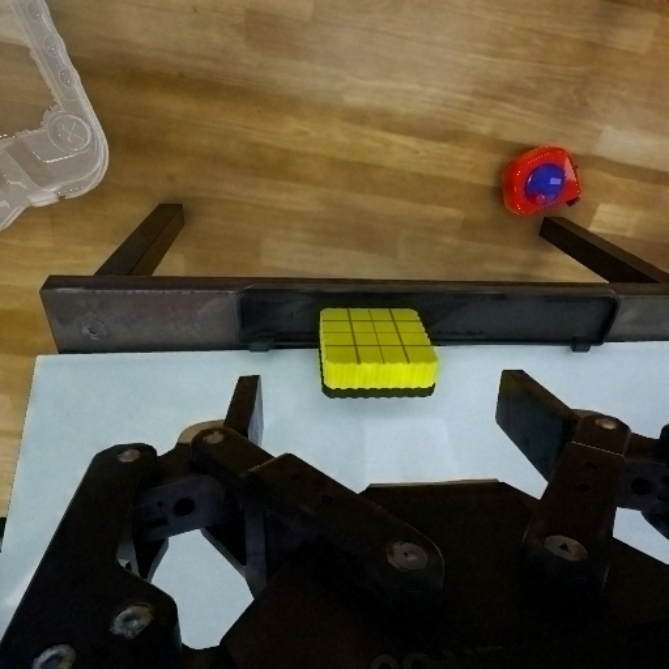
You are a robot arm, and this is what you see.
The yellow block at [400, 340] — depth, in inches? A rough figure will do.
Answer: approx. 8in
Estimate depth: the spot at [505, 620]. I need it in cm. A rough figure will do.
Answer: approx. 7cm
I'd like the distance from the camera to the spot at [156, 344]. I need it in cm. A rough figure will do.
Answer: approx. 24cm
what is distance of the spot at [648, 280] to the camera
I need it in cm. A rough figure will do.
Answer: approx. 30cm
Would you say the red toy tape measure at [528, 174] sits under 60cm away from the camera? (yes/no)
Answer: yes
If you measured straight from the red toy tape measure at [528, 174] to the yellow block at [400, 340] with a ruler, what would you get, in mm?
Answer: approx. 254mm
